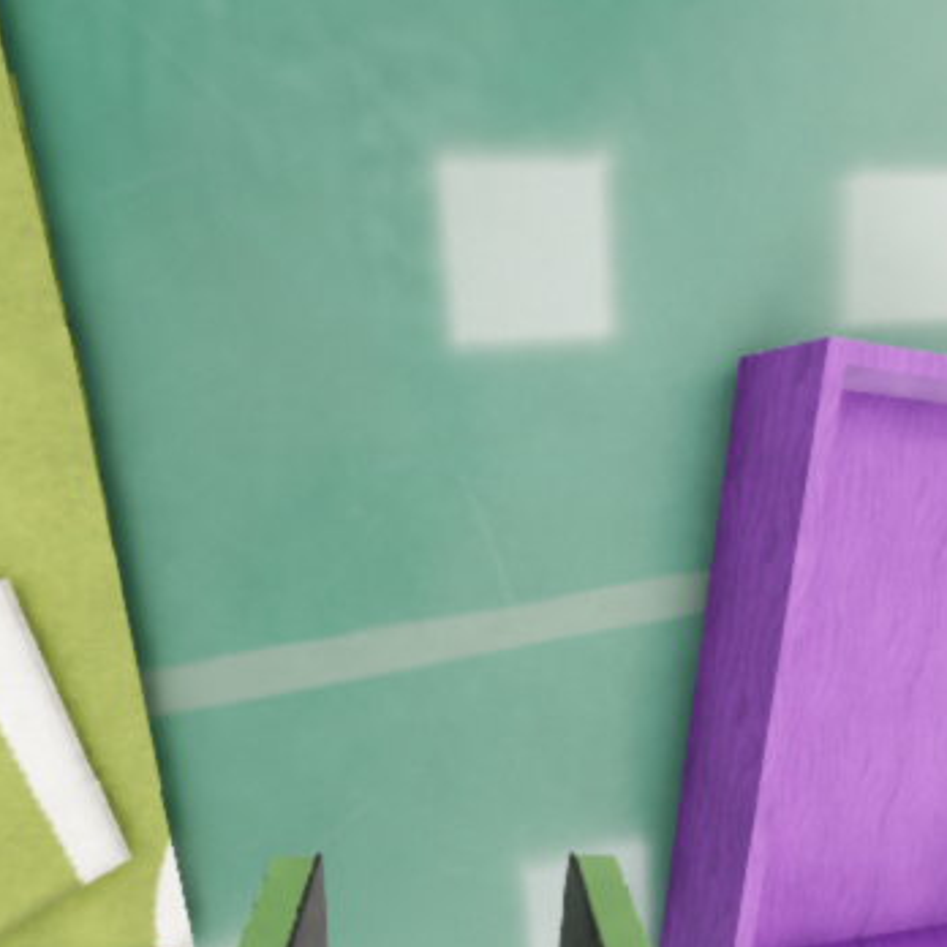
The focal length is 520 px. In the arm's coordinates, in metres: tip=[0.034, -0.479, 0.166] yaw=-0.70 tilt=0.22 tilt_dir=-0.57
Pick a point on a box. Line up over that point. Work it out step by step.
Box: pixel (864, 866)
Where the gripper would land: (391, 679)
Offset right in the image ≈ 0.226 m
Offset up in the image ≈ -0.116 m
Image right, in the arm's axes = (cos(yaw), sin(yaw)) = (cos(-0.70), sin(-0.70)) = (0.765, -0.644)
Image up, in the arm's axes = (-sin(yaw), cos(yaw)) = (0.644, 0.765)
Move = offset right * image right + offset up * image up = 0.226 * (0.765, -0.644) + (-0.116) * (0.644, 0.765) = (0.098, -0.234) m
Goal = tip + move = (0.034, -0.479) + (0.098, -0.234) = (0.132, -0.713) m
Distance to move = sqrt(0.098^2 + (-0.234)^2) = 0.254 m
Already lined up (within 0.02 m)? 0.254 >= 0.02, so no
